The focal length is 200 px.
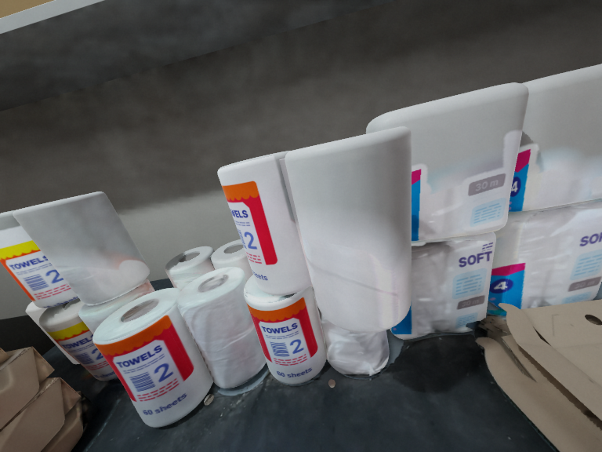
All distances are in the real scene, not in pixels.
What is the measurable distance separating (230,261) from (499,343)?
490 mm

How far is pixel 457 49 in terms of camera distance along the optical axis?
54.4 cm

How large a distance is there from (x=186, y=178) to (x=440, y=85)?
85.6 centimetres

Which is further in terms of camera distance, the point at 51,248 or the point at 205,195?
the point at 205,195

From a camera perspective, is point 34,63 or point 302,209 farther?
point 34,63

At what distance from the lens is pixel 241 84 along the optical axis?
22.93 inches

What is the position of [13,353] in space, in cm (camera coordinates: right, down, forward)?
(-45.1, 20.0, 30.6)

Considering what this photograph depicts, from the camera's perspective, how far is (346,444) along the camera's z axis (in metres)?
0.262

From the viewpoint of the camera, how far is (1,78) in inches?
18.68

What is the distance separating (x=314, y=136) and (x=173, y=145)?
1.533ft

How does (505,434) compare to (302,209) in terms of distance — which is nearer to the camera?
(302,209)

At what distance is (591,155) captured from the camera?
28.4cm

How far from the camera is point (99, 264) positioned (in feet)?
1.136

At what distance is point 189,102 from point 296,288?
0.664m

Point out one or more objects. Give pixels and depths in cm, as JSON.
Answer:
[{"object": "brown cardboard box blank", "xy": [585, 365], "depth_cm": 24.9}]

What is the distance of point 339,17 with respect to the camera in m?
0.524

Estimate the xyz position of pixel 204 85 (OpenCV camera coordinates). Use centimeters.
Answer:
(-29.0, -41.9, 58.6)

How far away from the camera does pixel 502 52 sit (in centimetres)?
54.5
